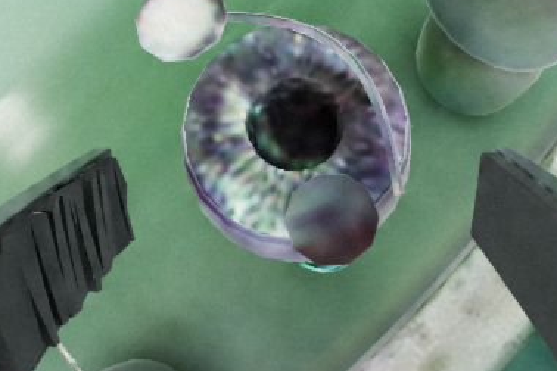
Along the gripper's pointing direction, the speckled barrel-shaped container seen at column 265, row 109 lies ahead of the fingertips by 0.8 cm.
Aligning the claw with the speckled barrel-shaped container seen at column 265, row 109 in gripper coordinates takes 0.7 cm to the left and 1.6 cm up.
